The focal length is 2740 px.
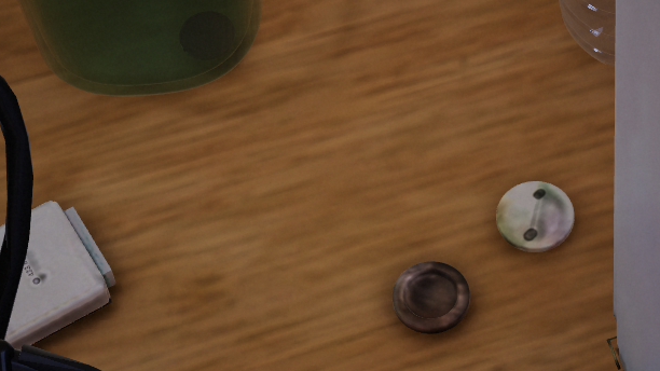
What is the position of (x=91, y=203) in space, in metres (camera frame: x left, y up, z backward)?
(0.088, -0.007, -1.008)

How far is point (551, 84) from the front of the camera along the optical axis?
1016mm

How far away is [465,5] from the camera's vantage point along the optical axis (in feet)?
3.403

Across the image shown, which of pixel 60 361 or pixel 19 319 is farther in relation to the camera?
pixel 19 319

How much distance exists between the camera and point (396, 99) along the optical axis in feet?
3.343

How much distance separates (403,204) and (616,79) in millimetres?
196

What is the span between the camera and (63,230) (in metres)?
0.985

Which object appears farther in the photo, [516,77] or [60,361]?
[516,77]

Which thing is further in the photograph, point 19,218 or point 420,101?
point 420,101

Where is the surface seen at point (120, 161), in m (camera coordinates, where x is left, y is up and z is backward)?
(0.078, 0.009, -1.016)

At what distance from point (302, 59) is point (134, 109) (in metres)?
0.066

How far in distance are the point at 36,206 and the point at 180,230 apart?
5.5 cm

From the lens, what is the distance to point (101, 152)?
1019 millimetres

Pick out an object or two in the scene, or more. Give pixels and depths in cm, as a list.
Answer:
- dark brown disc [427,305]: 96.9 cm
- small round disc [520,213]: 98.4 cm

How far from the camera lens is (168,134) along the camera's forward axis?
3.346 feet

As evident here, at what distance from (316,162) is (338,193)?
1.6 cm

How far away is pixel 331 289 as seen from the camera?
98.1 centimetres

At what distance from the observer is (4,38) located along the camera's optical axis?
41.26 inches
